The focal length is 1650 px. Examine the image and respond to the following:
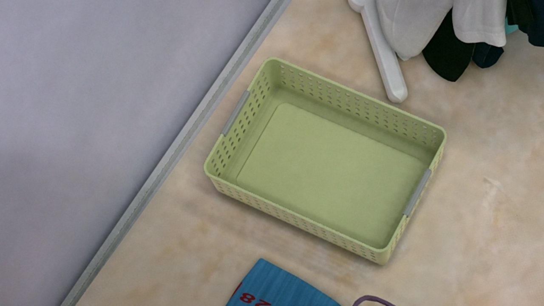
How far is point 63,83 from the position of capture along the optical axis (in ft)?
6.979

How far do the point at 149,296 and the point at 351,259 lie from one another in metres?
0.297

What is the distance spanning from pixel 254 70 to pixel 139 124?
0.225 meters

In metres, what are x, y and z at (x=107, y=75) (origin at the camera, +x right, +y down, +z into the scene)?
(-0.223, -0.104, 2.233)

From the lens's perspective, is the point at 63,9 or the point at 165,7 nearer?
the point at 63,9

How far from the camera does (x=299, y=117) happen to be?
248.4 centimetres

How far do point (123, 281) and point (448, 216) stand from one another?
482mm

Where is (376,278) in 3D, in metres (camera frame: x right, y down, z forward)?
(0.150, 0.179, 2.368)

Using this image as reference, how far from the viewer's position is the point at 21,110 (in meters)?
2.060

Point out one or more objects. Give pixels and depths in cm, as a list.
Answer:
- green plastic basket (366, 175): 243.3 cm

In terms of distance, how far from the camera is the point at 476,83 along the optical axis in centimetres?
248.0

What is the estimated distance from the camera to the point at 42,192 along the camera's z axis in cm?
222.2

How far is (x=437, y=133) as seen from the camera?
2380mm

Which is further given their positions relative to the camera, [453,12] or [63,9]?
[453,12]

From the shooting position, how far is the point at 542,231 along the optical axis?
2.370 m

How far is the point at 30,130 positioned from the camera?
210.8 centimetres

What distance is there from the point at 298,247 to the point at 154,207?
0.228 m
